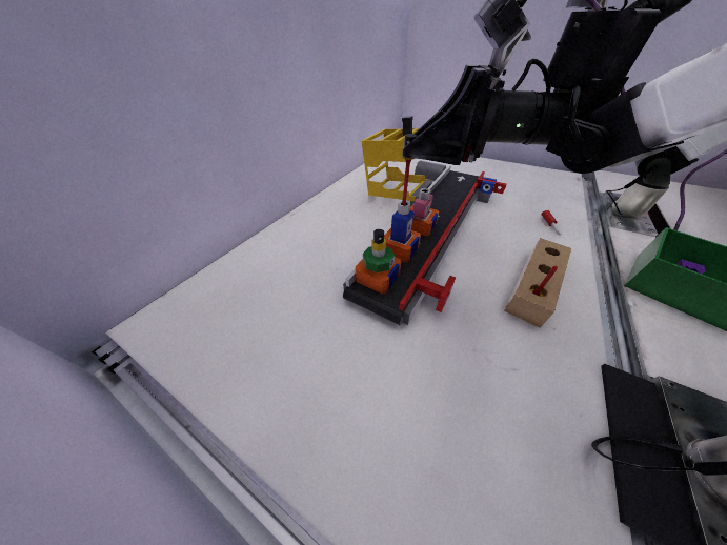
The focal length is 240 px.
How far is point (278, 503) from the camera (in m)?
0.26
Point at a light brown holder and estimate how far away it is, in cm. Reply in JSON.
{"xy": [543, 257], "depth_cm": 44.8}
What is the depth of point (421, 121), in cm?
101.5
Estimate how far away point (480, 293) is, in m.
0.45
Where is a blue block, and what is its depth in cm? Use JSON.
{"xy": [403, 231], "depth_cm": 43.7}
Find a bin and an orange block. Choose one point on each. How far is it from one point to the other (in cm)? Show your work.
Bin: at (725, 296), depth: about 35.9 cm
Orange block: at (363, 275), depth: about 40.2 cm
Gap in the image plane: about 54.4 cm
Depth gap = 40.2 - 35.9 = 4.3 cm
Distance = sqrt(gap in the image plane^2 + depth gap^2) = sqrt(54.4^2 + 4.3^2) = 54.6 cm
